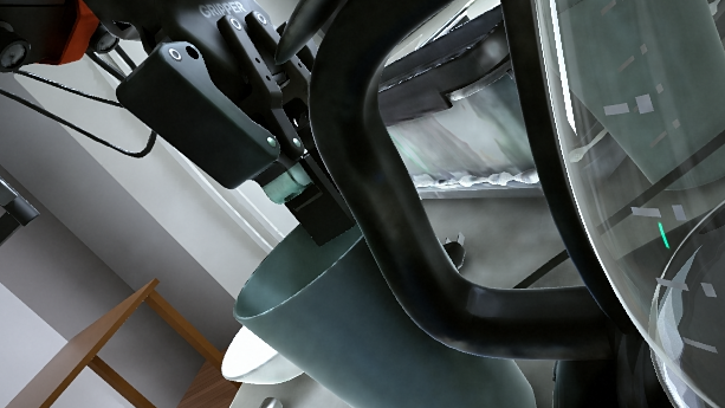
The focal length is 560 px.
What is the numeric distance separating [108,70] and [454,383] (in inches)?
13.21

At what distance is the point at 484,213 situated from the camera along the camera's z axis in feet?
1.502

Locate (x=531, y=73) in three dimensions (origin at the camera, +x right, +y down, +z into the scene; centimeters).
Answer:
(4.1, -3.2, 13.4)

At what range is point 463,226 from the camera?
466 mm

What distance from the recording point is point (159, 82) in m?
0.200

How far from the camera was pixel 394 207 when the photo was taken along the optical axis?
0.563 feet

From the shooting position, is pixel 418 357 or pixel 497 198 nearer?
pixel 418 357

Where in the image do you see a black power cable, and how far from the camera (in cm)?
[563,258], 30.8 cm

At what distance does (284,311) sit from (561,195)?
4.03 inches

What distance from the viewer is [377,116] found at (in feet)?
0.564

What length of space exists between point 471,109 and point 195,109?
0.633ft

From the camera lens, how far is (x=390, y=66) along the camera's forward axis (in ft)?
1.697

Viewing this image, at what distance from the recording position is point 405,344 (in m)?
0.207

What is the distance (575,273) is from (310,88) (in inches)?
8.67

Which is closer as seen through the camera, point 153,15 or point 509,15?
point 509,15

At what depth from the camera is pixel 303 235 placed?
0.275m

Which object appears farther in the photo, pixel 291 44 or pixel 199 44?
pixel 199 44

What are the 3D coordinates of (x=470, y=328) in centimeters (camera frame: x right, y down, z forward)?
(3.6, 4.2, 18.7)
